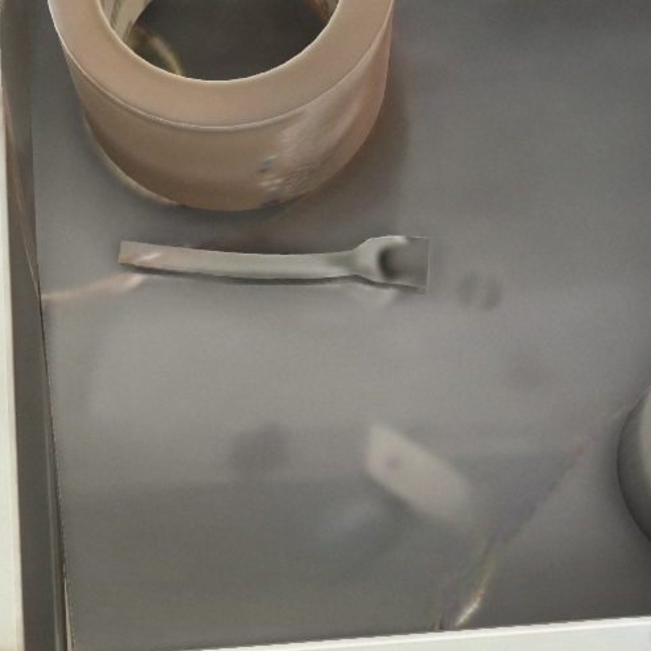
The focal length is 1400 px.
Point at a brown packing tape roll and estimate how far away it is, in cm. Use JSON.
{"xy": [268, 153], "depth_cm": 47.0}
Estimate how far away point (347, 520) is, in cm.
49.5
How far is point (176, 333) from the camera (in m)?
0.52
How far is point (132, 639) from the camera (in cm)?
49.1
